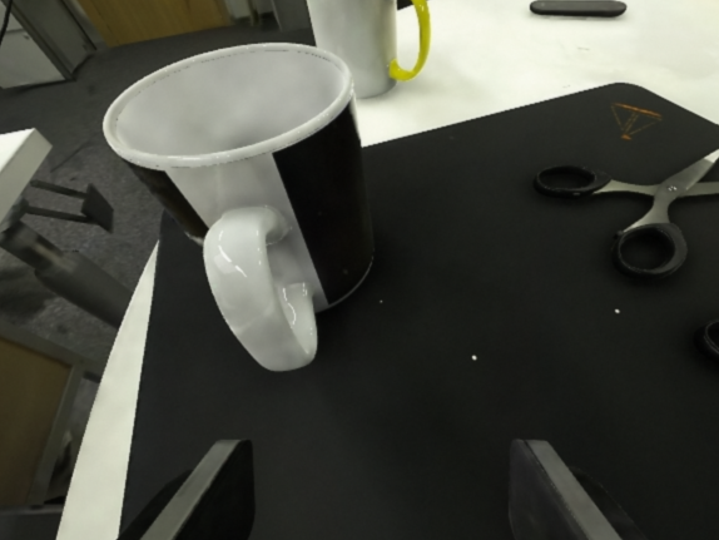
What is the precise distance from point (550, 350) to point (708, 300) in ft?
0.298

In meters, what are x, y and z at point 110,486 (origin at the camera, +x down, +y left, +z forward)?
(0.088, 0.101, 0.144)

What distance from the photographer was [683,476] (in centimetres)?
11.3

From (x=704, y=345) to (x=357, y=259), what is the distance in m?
0.163

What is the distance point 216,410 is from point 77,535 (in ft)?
0.195

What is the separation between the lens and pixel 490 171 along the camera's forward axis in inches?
8.76

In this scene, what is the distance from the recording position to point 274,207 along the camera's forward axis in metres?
0.108

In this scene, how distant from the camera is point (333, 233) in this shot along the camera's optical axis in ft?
0.435

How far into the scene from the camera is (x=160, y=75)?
13.1 centimetres

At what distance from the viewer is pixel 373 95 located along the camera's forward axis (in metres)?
0.305

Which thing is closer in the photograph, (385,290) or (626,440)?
(626,440)

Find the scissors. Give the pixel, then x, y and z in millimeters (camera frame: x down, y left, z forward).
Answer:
(674, 244), at (-14, -174, 157)

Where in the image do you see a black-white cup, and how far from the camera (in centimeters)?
[238, 118], 16.1 centimeters

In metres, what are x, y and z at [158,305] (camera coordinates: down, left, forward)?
(0.019, 0.114, 0.191)

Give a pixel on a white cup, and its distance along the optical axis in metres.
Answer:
(357,34), 0.261 metres

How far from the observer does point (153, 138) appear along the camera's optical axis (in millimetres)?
133

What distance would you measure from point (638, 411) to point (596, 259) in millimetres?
81

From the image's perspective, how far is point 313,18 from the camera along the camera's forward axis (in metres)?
0.269

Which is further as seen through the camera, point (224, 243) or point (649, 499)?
point (649, 499)
